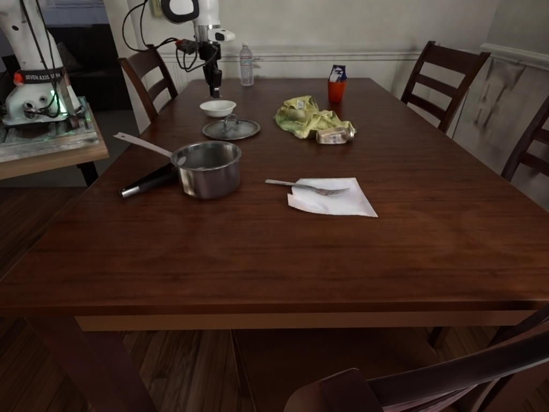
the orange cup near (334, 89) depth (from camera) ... 1.247 meters
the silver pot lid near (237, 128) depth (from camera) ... 0.999 meters
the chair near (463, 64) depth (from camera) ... 1.254 meters
